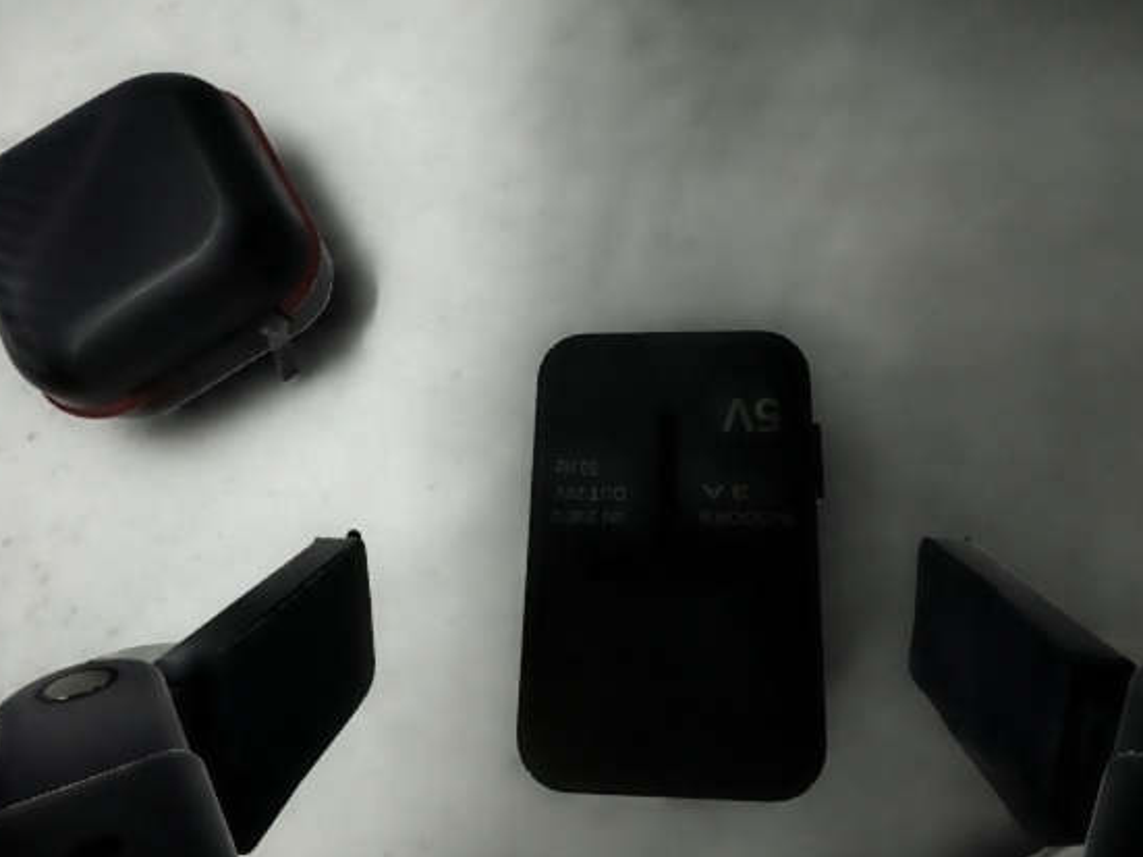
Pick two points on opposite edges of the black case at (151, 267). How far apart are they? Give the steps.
Real size: about 6.9 cm
Edges: (81, 105), (205, 389)
Size in pixels = sqrt((205 - 81)^2 + (389 - 105)^2) = 310 px
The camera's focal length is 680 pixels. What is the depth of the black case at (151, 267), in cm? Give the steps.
Distance = focal length * real size / size in pixels = 680 * 6.9 / 310 = 15.1 cm
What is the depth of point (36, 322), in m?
0.143
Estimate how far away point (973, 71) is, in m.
0.174
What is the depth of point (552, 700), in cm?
10.7
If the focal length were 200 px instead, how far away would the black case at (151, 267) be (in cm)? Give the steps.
Distance = focal length * real size / size in pixels = 200 * 6.9 / 310 = 4.5 cm
